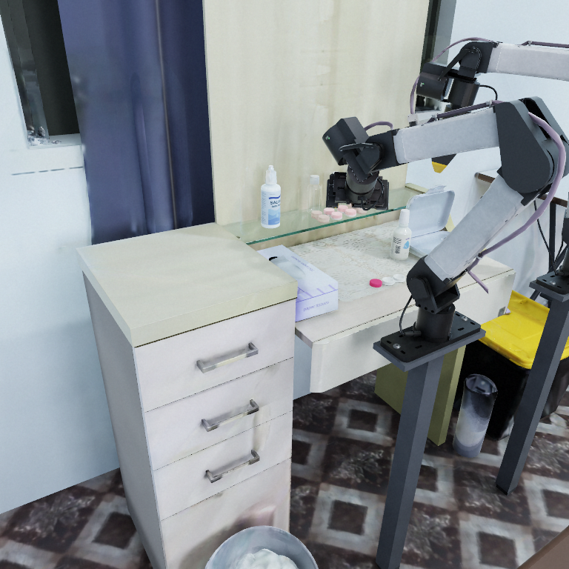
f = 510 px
- Distance (the grey container at <468, 429>, the white drawer at <259, 342>): 3.0 ft
- the grey container at <468, 429> length estimate: 0.9 ft
- est. length of the white drawer at <259, 342>: 1.0 ft
- larger camera distance the grey container at <468, 429> or the white solution bottle at <401, 253>: The grey container
